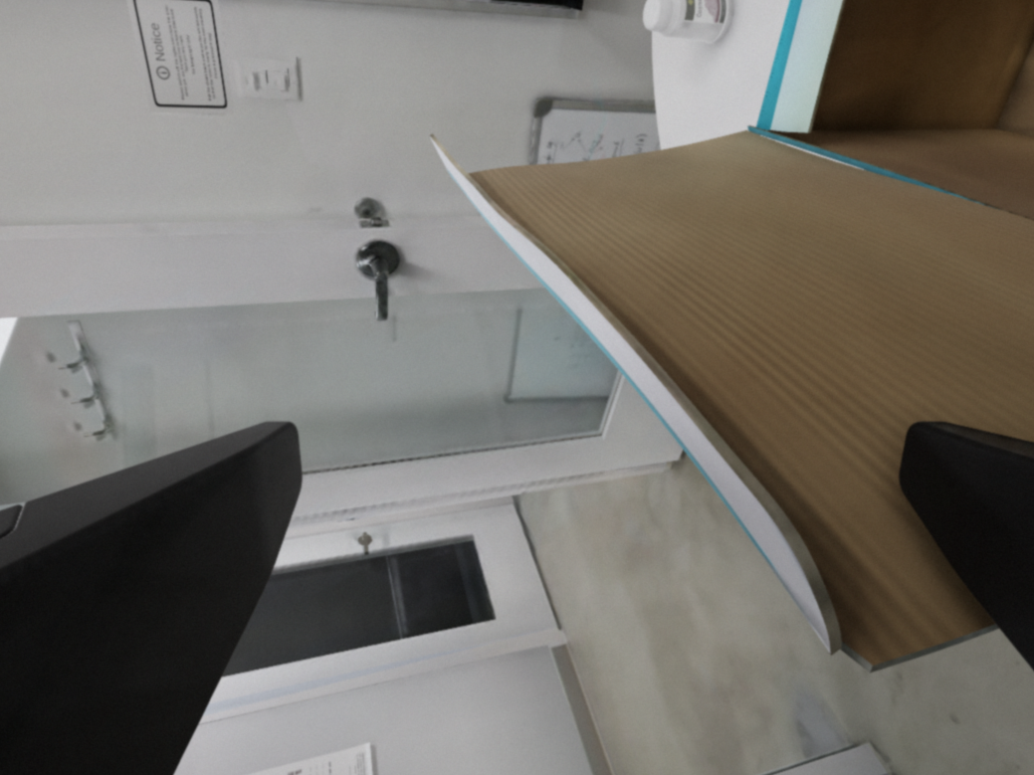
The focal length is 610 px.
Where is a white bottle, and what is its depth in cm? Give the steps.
Pixel: (716, 12)
Endpoints: (643, 16), (733, 16)
Apparent span = 733 − 643 = 90 px
True span ≈ 7.9 cm
Distance from the camera = focal length × true span ÷ apparent span = 610 × 7.9 ÷ 90 = 53.5 cm
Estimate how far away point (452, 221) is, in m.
1.276
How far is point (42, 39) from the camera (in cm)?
110.2
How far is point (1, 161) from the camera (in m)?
1.185
